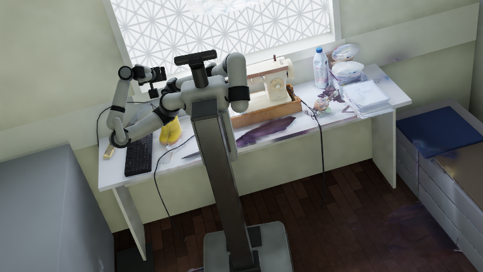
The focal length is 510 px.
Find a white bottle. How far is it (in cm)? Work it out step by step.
Pixel: (323, 69)
Opposite edges: (319, 52), (323, 88)
Size in pixels = sqrt((323 - 319)^2 + (88 - 52)^2) = 36 px
Physical size ≈ 21.3 cm
Distance from the camera = focal length * physical size / size in pixels = 510 * 21.3 / 36 = 301.8 cm
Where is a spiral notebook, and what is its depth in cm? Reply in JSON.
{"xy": [368, 98], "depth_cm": 269.1}
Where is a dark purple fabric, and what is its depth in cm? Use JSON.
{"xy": [260, 131], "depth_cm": 270.2}
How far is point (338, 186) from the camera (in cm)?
335.2
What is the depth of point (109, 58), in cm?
271.0
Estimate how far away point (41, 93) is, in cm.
273.5
